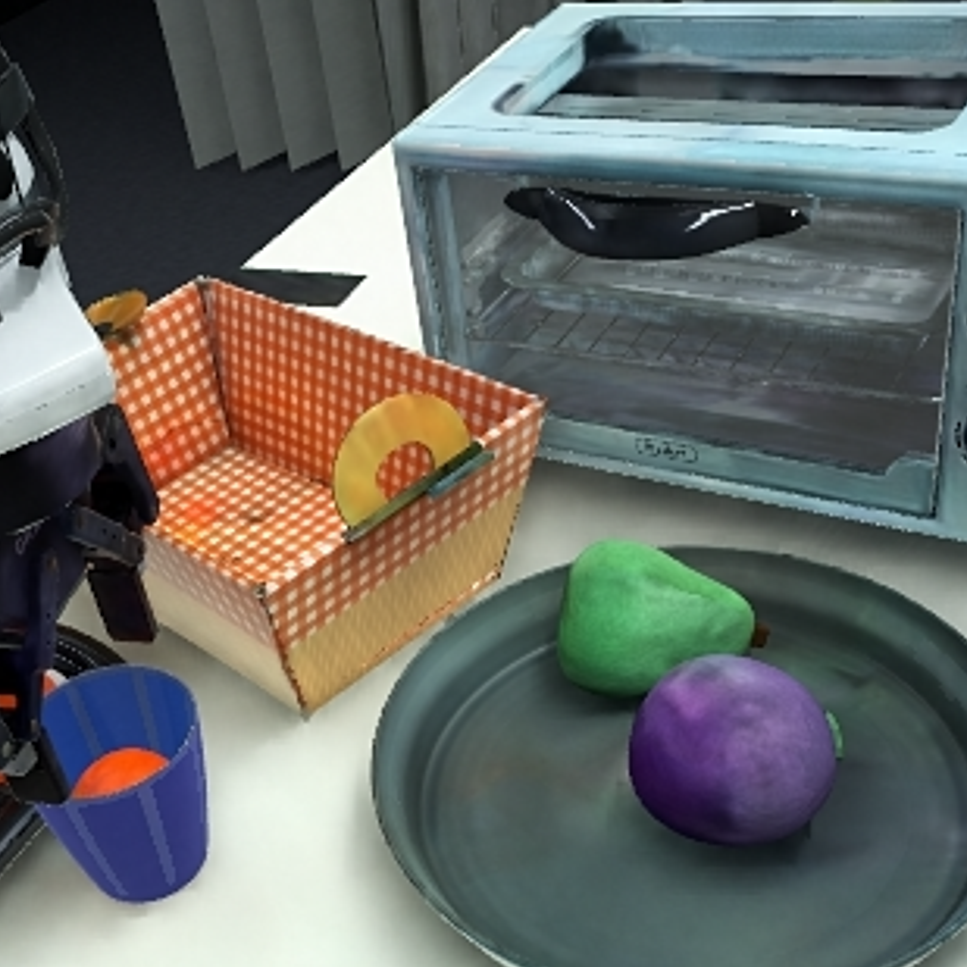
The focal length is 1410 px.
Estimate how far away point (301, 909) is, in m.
0.579
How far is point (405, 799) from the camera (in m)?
0.590
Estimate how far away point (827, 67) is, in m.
0.701
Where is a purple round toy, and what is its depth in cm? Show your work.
Position in the image: (749, 752)
Endpoints: (635, 714), (828, 791)
Size in the image = √((828 − 635)² + (791 − 714)²) = 208 px
Physical size ≈ 7.5 cm
Depth = focal length × physical size ÷ size in the image = 1410 × 7.5 ÷ 208 = 50.8 cm
